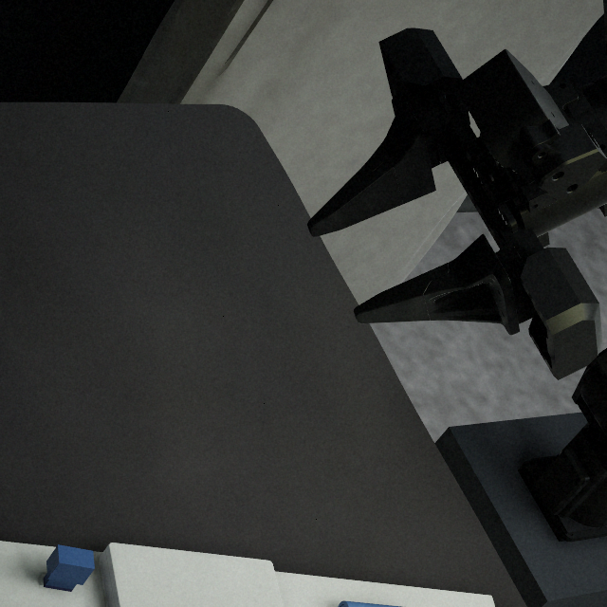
Measured from the camera, point 181,400 is 1.29 m away.
Measured from the camera, point 139,580 is 1.15 m away.
Measured from the camera, point 213,23 is 2.07 m away.
Measured from the camera, point 588,26 is 2.30 m away.
